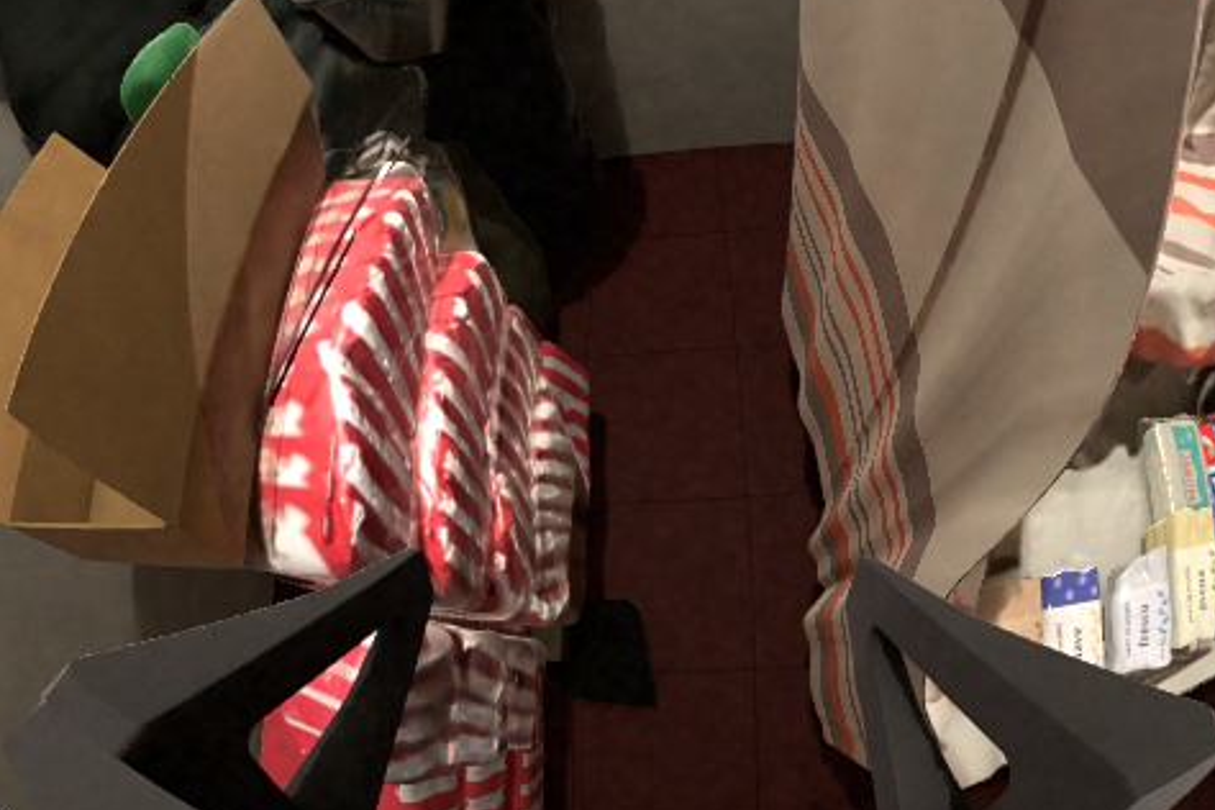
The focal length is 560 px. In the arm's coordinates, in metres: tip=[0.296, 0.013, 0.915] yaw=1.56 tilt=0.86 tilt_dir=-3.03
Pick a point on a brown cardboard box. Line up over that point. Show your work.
Brown cardboard box: pixel (119, 416)
Where the gripper would land: (721, 627)
Gap right in the picture ≈ -0.312 m
Gap up in the picture ≈ 0.044 m
Picture right, in the arm's axes = (cos(yaw), sin(yaw)) = (cos(1.56), sin(1.56)) = (0.011, 1.000)
Picture up, in the arm's axes = (-sin(yaw), cos(yaw)) = (-1.000, 0.011)
Move = gap right × picture right + gap up × picture up = -0.312 × (0.011, 1.000) + 0.044 × (-1.000, 0.011) = (-0.047, -0.312) m
Goal = tip + move = (0.296, 0.013) + (-0.047, -0.312) = (0.249, -0.299) m
Length of the move = √((-0.047)² + (-0.312)²) = 0.316 m
Lined up before the move (within 0.02 m)? 0.316 ≥ 0.02, so no
